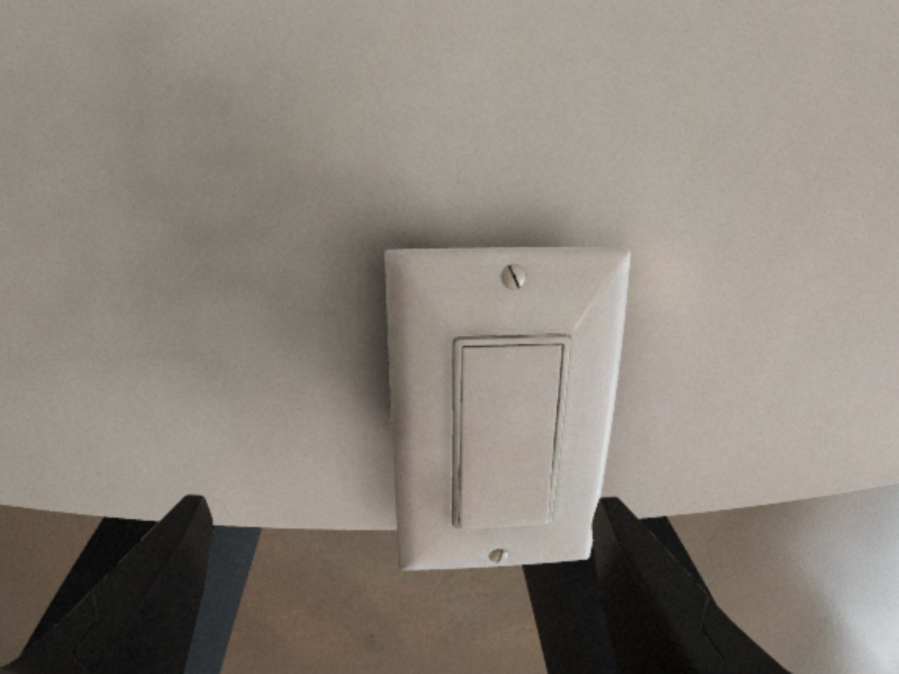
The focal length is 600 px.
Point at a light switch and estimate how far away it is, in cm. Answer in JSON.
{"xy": [515, 355], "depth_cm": 16.9}
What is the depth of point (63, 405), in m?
0.211
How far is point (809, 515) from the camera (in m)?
1.210
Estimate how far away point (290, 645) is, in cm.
130.0
